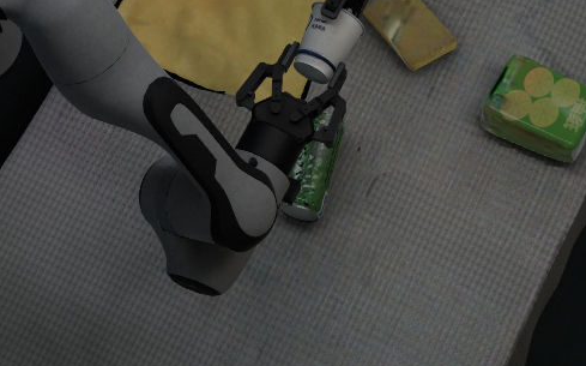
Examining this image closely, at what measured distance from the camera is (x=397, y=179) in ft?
15.48

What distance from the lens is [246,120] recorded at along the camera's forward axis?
475.0 centimetres

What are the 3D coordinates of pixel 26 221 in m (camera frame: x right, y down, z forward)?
(-0.349, 0.050, 4.701)

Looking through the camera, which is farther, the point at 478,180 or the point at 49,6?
the point at 478,180

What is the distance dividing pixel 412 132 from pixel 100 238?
1.431ft

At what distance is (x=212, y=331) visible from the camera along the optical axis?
4.64 m

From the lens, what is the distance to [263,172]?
428.4 centimetres

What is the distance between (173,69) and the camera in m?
4.78

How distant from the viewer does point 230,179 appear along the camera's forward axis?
423.2cm

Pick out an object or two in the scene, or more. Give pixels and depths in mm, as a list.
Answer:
- green tissue pack [538,111]: 4682 mm
- white cup [338,40]: 4468 mm
- yellow sponge [394,17]: 4773 mm

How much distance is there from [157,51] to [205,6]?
90 millimetres

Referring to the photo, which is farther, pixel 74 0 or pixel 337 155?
pixel 337 155

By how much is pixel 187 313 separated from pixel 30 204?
25.8cm

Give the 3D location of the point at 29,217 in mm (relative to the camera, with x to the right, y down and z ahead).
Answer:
(-346, 46, 4703)

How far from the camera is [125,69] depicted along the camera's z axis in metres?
4.15

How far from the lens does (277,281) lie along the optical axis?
466.7 cm

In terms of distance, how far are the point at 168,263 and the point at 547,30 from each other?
0.72m
